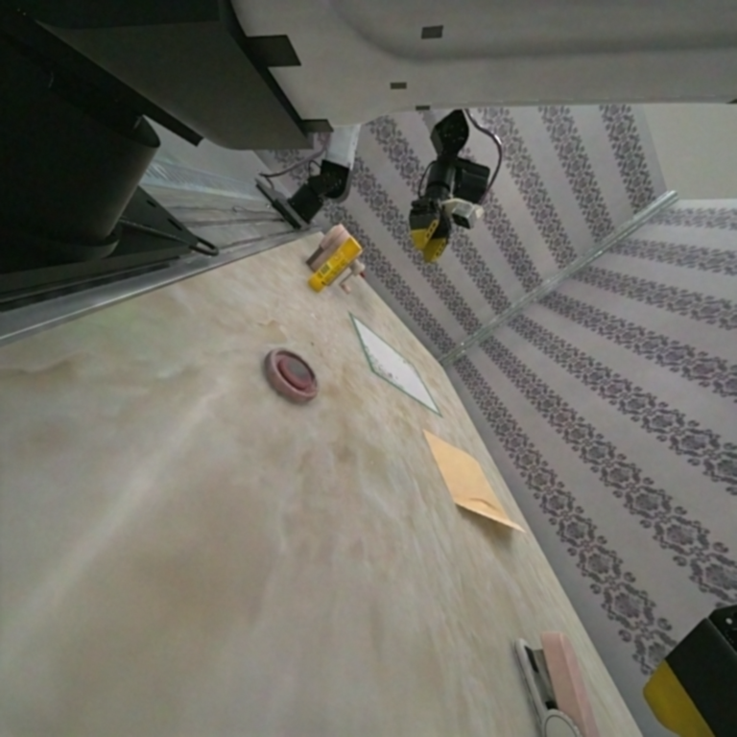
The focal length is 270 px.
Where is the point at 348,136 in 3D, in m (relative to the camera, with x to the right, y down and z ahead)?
(-0.041, -0.481, 0.555)

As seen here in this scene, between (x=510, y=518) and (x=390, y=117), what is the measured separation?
1.086 metres

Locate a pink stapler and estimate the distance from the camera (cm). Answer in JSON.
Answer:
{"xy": [565, 708], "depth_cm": 18.9}

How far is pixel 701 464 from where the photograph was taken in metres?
0.479

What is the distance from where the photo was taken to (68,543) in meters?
0.081

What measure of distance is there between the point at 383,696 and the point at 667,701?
0.607ft

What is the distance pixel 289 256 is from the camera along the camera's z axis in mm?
434

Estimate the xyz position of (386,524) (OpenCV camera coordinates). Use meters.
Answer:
(0.013, 0.118, 0.202)

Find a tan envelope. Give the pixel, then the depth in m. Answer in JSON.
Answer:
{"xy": [461, 487], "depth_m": 0.370}

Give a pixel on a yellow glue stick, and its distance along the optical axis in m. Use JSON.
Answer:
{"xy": [323, 273], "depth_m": 0.408}

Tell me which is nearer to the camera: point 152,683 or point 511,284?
point 152,683

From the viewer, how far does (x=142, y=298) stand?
6.22 inches

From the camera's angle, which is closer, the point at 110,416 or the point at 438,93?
the point at 438,93

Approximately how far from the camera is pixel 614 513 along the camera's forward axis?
1.686 feet

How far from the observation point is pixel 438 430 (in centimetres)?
47.4

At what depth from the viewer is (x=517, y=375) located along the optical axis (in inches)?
35.13

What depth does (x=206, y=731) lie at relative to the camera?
7.9 cm

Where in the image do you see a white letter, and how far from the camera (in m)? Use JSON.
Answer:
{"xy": [389, 369], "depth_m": 0.468}

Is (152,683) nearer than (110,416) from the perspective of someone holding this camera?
Yes

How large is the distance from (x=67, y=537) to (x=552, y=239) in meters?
1.283

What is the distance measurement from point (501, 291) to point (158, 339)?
1.157 meters
